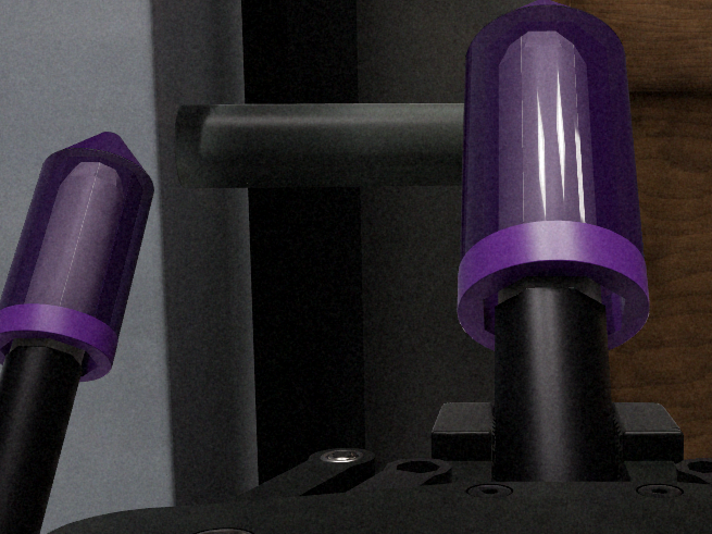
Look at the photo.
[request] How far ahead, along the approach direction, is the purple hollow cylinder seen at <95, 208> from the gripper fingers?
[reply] approx. 120 mm
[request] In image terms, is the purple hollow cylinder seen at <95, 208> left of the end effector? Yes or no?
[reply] yes
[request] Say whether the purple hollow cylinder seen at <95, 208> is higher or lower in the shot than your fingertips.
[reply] higher
